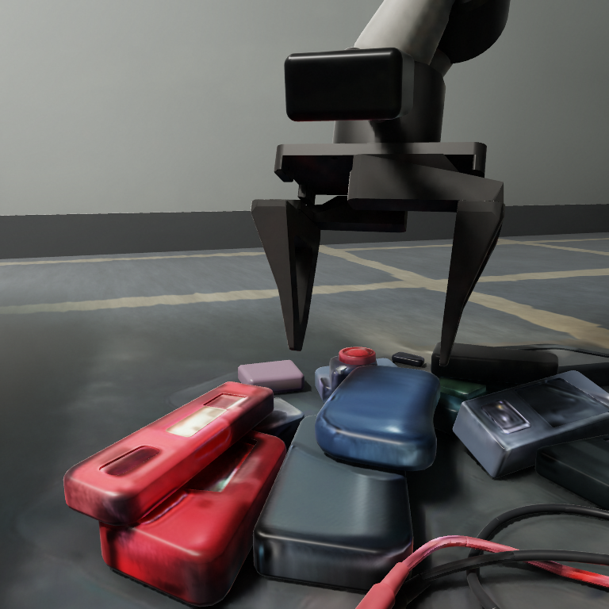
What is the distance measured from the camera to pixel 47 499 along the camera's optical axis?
0.845 feet

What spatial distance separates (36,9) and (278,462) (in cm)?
133.8

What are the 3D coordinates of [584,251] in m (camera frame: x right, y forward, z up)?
(0.676, 1.313, 0.127)

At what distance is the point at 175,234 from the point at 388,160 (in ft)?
3.956

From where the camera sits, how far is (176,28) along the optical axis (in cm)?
132.2

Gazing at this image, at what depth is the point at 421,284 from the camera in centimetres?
86.1

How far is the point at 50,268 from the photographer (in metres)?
1.092

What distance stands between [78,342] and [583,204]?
1.839 meters

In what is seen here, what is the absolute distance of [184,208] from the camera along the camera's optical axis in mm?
1405

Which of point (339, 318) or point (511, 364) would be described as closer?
point (511, 364)

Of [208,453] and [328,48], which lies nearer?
[208,453]

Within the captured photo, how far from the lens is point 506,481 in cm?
27.0

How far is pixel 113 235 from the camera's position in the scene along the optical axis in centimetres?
134.3

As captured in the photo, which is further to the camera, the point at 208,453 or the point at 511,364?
the point at 511,364

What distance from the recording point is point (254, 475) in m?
0.233

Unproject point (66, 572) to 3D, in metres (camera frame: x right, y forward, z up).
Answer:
(-0.091, 0.207, -0.102)

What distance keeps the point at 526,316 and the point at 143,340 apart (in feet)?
1.397
